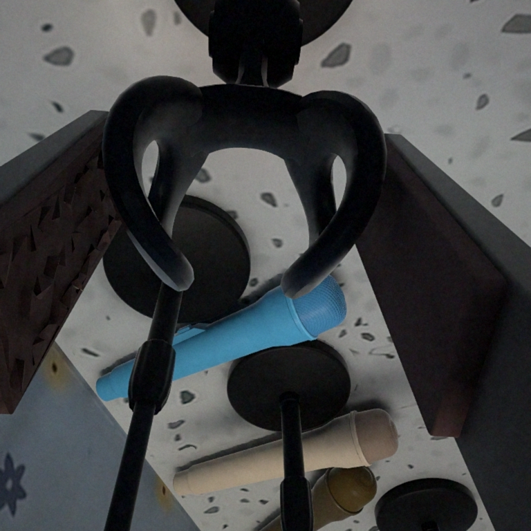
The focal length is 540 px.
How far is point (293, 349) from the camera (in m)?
0.46
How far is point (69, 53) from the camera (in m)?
0.34
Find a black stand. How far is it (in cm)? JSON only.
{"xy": [267, 30], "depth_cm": 9.5}
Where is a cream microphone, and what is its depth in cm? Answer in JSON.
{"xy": [381, 438], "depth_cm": 47.8}
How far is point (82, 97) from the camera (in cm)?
35.2
